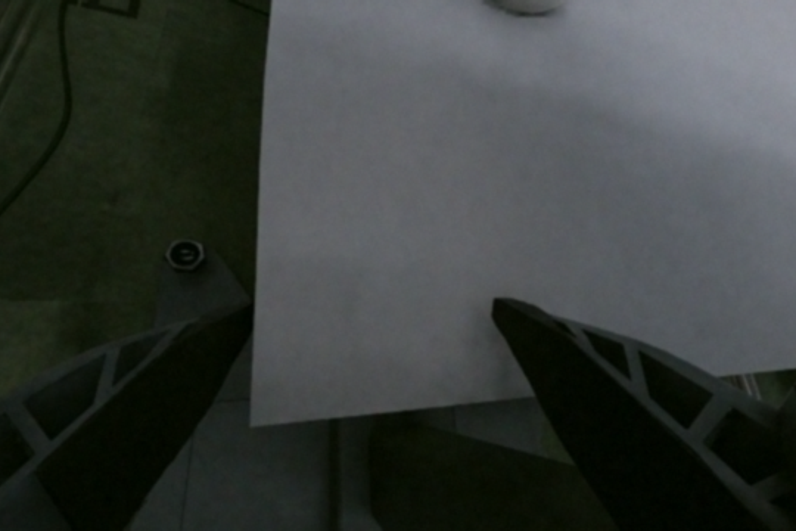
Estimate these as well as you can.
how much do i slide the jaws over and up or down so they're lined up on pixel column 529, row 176 73 millimeters right, 43 millimeters up
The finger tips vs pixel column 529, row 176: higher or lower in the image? lower
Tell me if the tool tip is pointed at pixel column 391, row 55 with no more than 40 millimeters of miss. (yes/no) no
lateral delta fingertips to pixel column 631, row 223 130 millimeters right
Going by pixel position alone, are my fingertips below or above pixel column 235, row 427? above
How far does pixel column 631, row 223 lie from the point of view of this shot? roughly 163 millimeters
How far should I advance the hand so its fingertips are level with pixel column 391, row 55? roughly 80 millimeters
